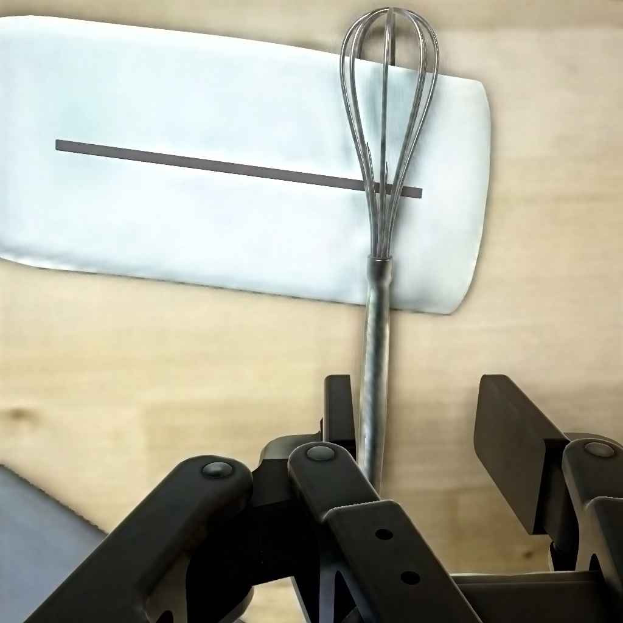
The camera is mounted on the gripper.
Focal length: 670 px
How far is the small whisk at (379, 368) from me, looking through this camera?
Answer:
~19 centimeters.
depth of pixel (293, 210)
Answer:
~18 centimeters.
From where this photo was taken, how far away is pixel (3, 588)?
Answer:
~17 centimeters.
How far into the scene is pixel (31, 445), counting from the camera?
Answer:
~20 centimeters.
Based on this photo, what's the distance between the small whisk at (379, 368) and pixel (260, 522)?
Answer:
~8 centimeters.
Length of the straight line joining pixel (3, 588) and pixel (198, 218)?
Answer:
~10 centimeters.
